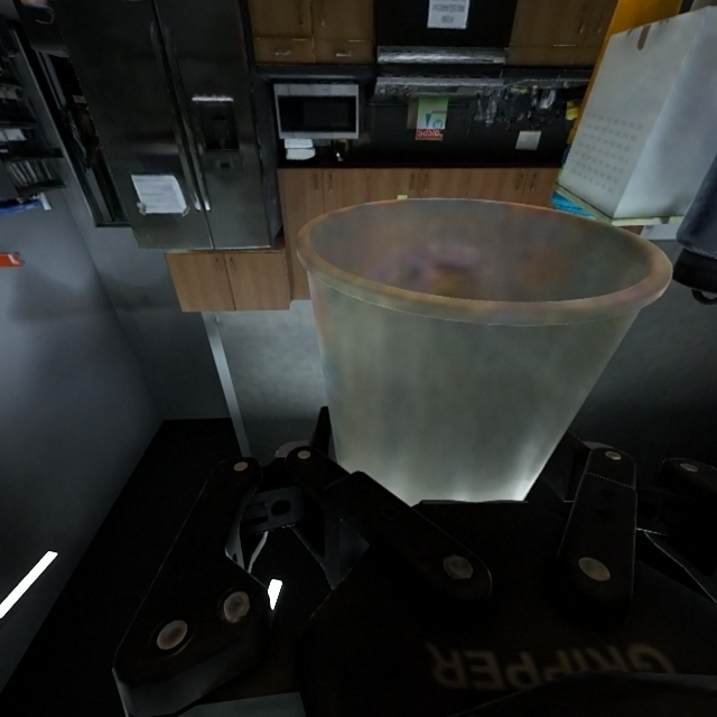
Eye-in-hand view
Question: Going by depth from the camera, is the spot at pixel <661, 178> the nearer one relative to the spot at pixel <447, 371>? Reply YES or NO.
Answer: NO

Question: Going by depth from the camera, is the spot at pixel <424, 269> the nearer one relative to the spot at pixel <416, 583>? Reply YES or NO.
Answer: NO

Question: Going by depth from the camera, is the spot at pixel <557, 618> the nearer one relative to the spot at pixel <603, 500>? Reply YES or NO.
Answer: YES

